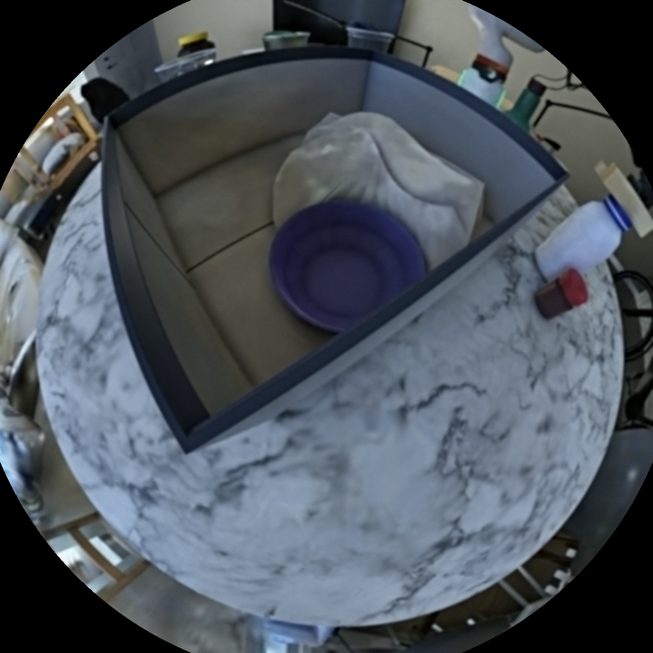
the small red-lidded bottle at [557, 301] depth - 16 cm
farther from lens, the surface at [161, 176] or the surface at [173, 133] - The surface at [161, 176]
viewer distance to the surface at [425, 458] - 14 cm
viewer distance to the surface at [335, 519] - 13 cm
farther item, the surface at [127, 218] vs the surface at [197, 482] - The surface at [197, 482]
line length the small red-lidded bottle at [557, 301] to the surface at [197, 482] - 34 cm
